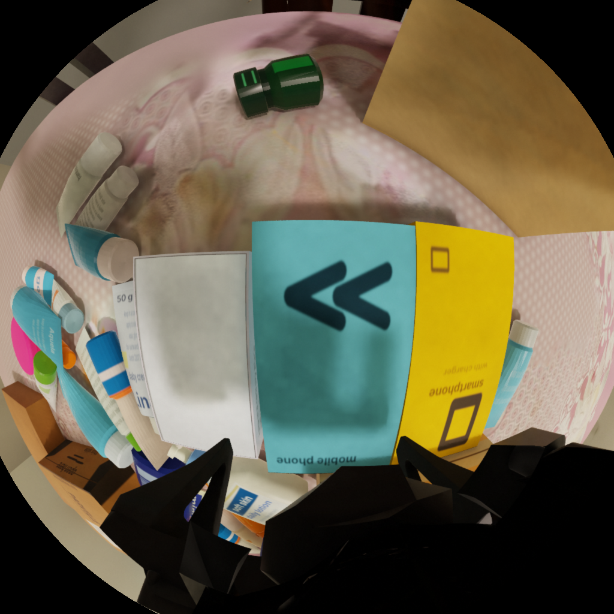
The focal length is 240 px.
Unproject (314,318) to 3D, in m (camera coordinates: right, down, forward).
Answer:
(0.004, 0.006, 0.124)

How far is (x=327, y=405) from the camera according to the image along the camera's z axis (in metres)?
0.13

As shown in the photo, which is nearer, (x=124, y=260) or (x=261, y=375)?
(x=261, y=375)

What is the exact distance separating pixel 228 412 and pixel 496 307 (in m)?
0.20

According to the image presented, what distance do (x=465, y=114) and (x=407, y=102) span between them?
4.2 centimetres

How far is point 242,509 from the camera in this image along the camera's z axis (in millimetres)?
167

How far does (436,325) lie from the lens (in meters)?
0.12

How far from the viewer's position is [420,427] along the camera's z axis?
13.5cm

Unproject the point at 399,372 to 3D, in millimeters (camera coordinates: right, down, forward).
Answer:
(55, 39, 129)

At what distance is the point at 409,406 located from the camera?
0.432ft

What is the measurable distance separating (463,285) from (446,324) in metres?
0.03

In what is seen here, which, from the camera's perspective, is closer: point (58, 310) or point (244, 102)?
point (244, 102)

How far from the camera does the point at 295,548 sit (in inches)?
0.41

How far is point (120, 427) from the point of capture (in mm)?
169

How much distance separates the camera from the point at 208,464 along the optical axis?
84mm

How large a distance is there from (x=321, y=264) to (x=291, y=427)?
10.0 cm

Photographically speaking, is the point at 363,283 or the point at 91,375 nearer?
the point at 363,283
